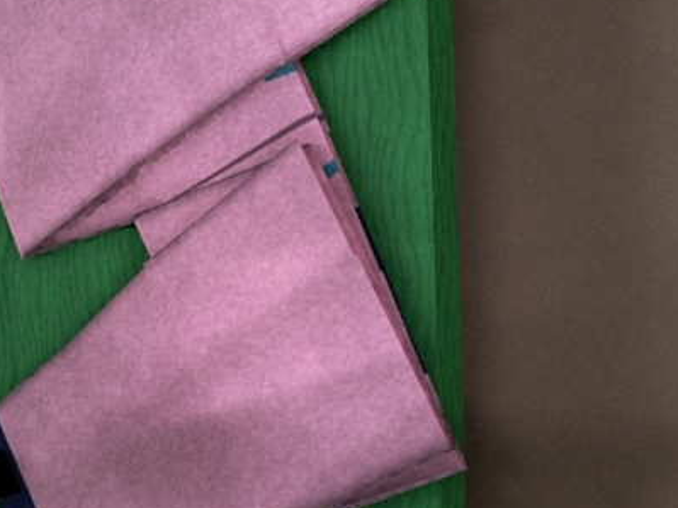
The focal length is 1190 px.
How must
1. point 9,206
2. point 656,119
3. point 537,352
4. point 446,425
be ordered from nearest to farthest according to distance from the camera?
point 446,425, point 656,119, point 537,352, point 9,206

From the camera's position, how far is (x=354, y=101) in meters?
0.437

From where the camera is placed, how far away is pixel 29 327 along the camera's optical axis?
0.538 metres

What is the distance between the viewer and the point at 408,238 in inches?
16.92

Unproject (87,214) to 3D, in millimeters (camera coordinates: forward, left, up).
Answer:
(506, 108, 17)

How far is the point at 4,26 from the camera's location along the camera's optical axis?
51.5 centimetres

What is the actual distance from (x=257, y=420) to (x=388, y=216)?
9.3 centimetres

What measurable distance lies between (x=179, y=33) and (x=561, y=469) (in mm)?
234

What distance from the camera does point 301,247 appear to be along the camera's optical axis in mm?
434

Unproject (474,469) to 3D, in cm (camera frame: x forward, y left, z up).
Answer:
(51.3, -5.8, -9.2)

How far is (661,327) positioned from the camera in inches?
18.31

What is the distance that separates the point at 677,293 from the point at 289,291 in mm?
148

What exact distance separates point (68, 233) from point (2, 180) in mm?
44

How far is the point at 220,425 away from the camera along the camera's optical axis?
463 mm

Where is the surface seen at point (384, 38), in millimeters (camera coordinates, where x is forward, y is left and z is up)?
(427, -16, 77)

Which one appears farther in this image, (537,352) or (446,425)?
(537,352)

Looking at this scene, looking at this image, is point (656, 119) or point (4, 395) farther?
point (4, 395)

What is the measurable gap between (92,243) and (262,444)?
12.6 cm

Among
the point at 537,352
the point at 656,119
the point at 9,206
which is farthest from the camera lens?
the point at 9,206

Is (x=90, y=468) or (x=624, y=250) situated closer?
(x=624, y=250)

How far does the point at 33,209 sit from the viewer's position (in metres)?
0.518

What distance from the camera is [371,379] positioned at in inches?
16.65
